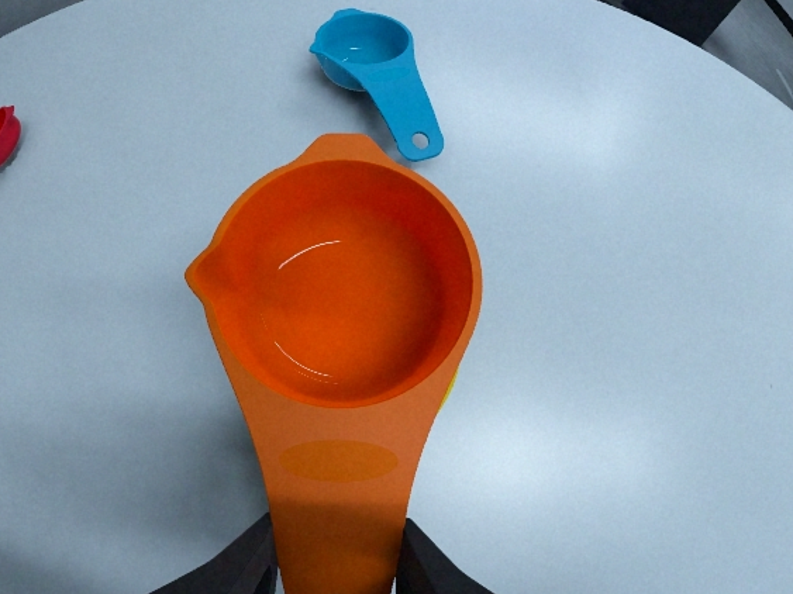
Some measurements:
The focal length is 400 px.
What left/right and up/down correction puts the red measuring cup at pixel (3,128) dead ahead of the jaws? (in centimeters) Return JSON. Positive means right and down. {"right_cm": -29.0, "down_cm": -19.0}
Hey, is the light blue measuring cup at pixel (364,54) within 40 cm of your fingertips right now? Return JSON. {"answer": true}
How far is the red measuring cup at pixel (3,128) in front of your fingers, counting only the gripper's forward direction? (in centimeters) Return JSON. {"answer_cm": 17.2}
